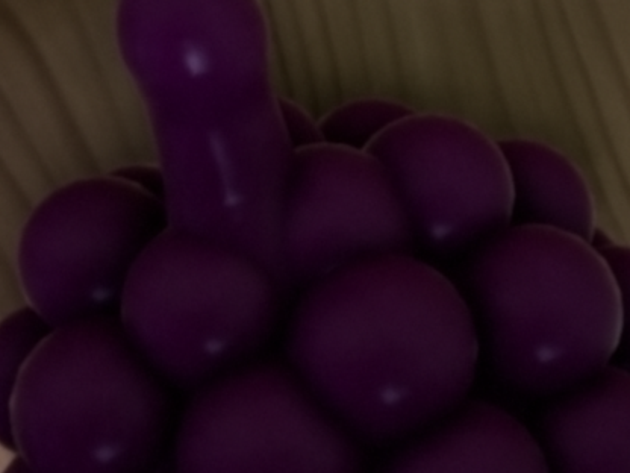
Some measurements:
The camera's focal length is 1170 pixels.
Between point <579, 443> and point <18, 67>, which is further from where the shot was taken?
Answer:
Point <18, 67>.
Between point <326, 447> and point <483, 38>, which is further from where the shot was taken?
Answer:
Point <483, 38>.
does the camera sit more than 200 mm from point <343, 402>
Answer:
No.
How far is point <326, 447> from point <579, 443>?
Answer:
About 20 mm.
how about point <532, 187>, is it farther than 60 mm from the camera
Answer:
Yes.
